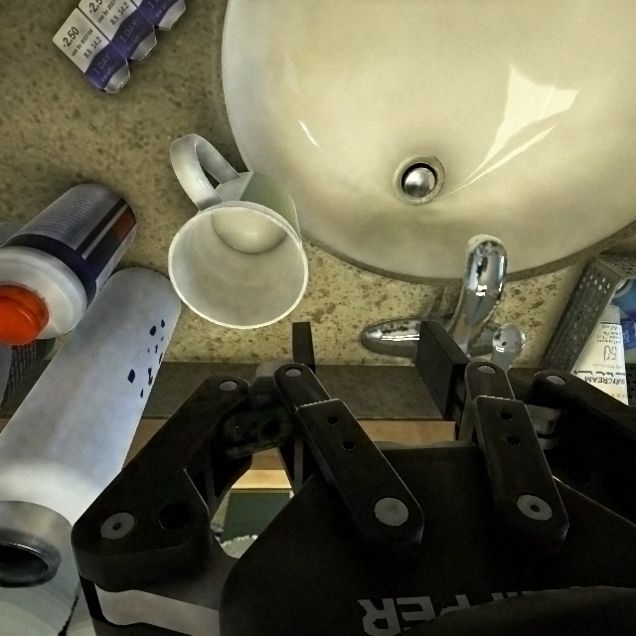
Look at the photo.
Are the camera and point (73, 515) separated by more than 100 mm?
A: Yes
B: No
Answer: A: Yes
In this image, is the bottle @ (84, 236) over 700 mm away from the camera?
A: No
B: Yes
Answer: A: No
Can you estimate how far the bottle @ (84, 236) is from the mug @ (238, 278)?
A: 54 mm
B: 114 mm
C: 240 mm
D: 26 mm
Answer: B: 114 mm
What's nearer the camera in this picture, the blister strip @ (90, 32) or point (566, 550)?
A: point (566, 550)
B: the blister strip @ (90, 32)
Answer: A: point (566, 550)
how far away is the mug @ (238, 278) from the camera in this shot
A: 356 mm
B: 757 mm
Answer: A: 356 mm
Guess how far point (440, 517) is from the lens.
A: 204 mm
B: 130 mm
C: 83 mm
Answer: C: 83 mm
